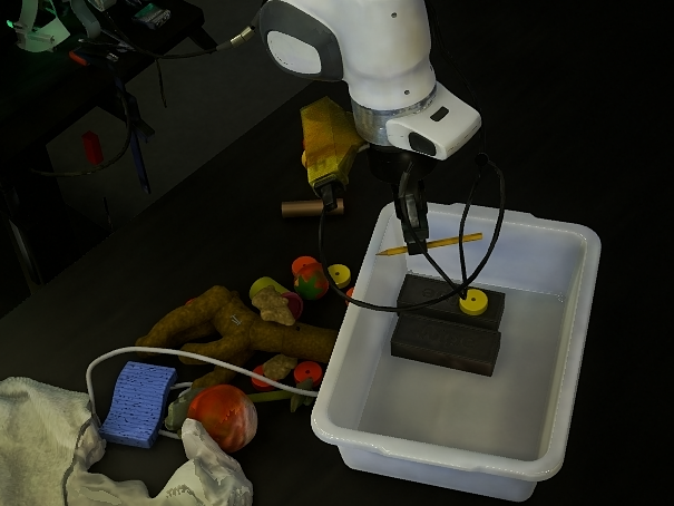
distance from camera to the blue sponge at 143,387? 1.45 metres
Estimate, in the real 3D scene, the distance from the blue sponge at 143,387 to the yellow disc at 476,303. 0.41 metres
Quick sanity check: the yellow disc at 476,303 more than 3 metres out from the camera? No
